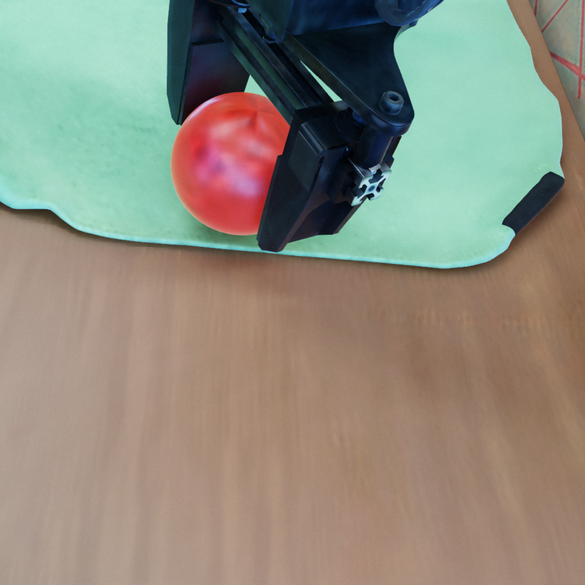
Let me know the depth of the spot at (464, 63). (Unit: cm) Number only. 35.0
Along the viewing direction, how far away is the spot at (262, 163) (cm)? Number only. 21.9
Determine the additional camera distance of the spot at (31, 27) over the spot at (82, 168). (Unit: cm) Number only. 3.8
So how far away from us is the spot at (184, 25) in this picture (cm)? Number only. 22.2
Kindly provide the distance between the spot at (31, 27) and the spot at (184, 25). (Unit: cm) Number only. 10.2
